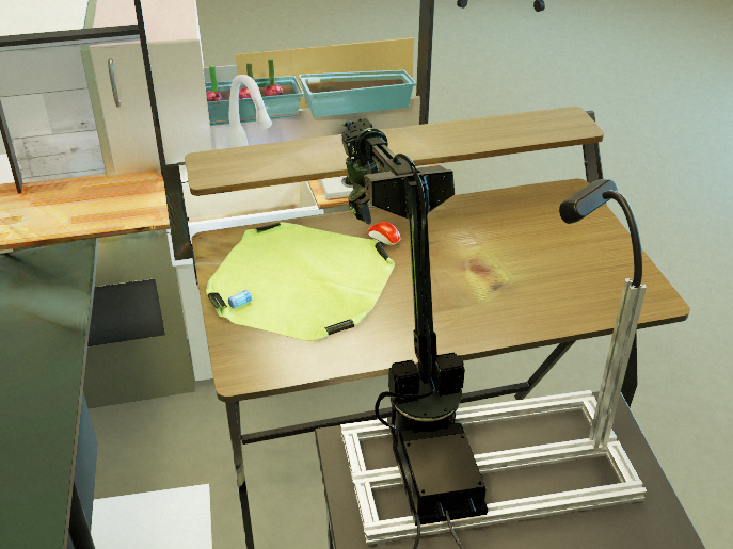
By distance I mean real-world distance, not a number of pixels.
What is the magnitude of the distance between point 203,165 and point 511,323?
0.618 metres

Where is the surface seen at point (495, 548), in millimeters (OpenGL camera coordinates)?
(166, -352, -1163)

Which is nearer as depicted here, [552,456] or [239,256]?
[552,456]

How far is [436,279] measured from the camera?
5.160 ft

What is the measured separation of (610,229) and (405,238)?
385mm

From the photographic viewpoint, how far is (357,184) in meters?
1.473

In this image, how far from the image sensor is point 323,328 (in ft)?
4.780

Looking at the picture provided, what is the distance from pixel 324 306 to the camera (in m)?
1.515

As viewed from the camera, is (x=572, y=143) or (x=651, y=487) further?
(x=572, y=143)

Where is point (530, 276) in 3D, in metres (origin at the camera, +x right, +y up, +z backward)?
(0.288, -0.004, -1.580)

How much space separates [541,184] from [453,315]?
1.456ft

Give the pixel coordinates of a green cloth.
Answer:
(291, 262)

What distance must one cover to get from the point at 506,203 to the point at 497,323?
1.164 ft

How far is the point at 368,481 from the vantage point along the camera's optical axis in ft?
3.986

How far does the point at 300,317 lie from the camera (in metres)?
1.494

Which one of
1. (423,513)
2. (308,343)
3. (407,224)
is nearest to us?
(423,513)

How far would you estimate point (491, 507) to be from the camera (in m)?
1.183

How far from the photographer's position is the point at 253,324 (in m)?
1.478
